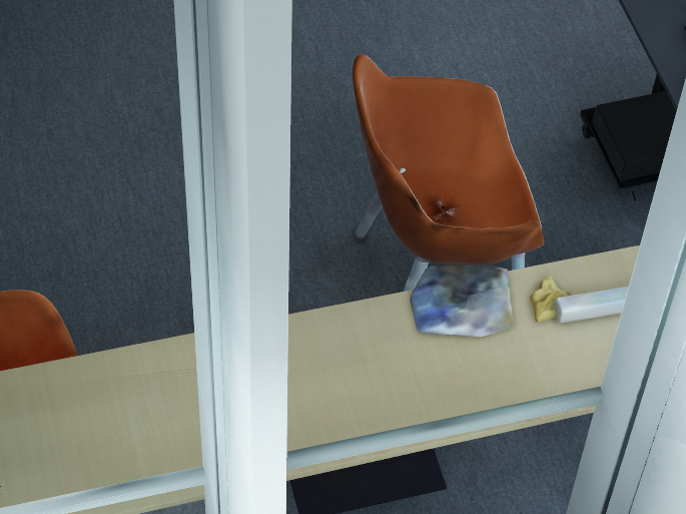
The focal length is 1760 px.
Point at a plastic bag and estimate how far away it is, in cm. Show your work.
Pixel: (454, 302)
Opposite edges: (409, 301), (510, 301)
Size in pixels = 510 - 409 = 101 px
Real size ≈ 25.8 cm
Distance = focal length · real size / size in pixels = 1760 · 25.8 / 101 = 449.6 cm
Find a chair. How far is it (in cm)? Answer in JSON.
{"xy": [463, 190], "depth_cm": 515.8}
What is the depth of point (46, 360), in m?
4.426
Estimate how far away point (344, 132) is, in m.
5.710
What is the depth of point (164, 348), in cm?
432.1
